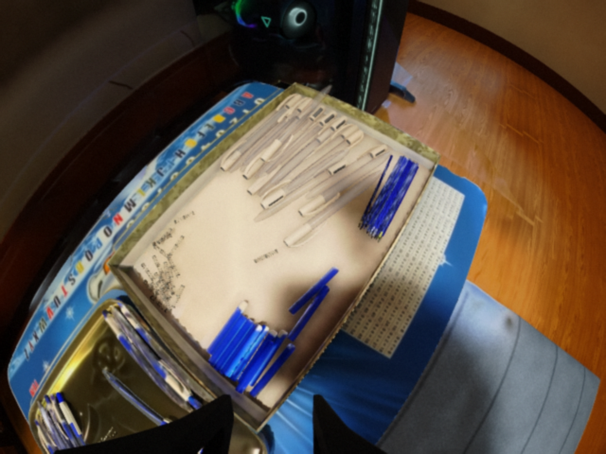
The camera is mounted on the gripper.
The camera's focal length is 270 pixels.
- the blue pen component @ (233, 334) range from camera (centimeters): 20.8
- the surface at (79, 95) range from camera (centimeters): 40.6
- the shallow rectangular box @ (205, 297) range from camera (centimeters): 22.8
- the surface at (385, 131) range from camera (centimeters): 29.0
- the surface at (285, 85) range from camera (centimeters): 56.2
